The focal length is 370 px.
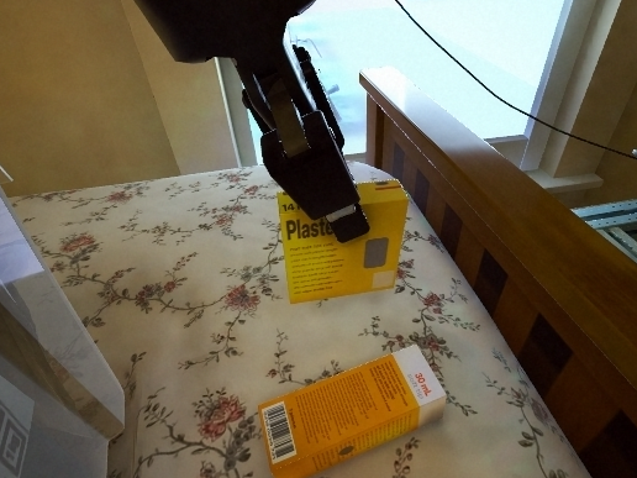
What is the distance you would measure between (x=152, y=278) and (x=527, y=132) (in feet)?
3.401

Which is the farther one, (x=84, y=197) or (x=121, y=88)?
(x=121, y=88)

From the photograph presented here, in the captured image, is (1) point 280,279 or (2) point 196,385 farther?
(1) point 280,279

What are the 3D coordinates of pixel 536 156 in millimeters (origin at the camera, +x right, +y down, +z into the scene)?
(644, -244, 1062)

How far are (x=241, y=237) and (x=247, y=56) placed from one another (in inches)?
14.22

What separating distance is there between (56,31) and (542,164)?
1232 mm

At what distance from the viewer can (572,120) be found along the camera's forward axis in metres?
0.952

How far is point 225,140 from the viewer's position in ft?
2.831

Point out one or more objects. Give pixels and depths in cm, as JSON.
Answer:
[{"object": "orange small box", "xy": [390, 392], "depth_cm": 28.7}]

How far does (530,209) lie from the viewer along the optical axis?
1.094 feet

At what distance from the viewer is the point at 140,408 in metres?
0.350

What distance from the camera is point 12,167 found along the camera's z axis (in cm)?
85.7

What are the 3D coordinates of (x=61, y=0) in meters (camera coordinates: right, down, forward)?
(-0.449, -0.419, 0.676)

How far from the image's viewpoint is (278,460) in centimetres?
26.5

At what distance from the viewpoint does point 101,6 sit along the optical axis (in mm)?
688

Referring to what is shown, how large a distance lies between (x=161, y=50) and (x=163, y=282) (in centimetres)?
51.9

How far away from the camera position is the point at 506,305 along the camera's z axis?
390 mm

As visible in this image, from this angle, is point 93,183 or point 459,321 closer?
point 459,321
